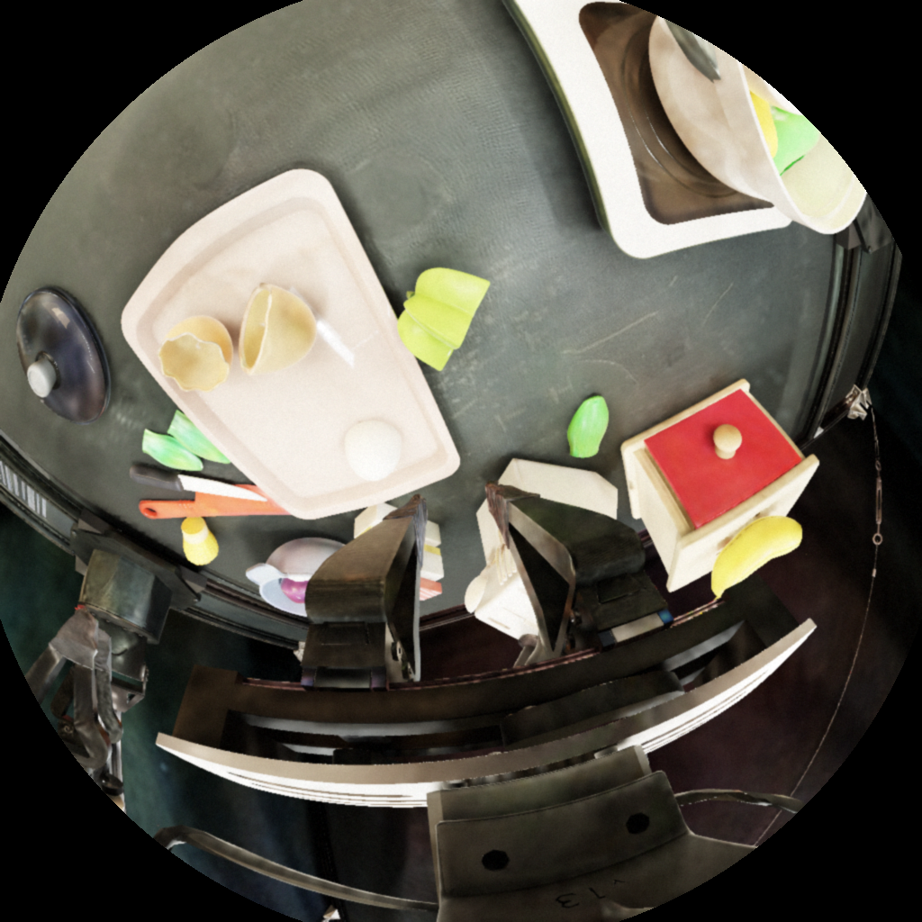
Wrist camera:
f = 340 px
In the tool frame, the up-or-down offset from the tool line to the dark round lid at (x=89, y=402) is 6 cm up.
In the tool frame, the up-or-down offset from the tool line to the spot at pixel (x=320, y=352) is 6 cm up.
The horizontal offset in the image from the tool tip to the white egg at (x=368, y=441) is 5 cm left.
Measured from the fingertips, the wooden box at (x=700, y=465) is 20 cm away.
With respect to the fingers, the dark round lid at (x=89, y=402) is located on the left.
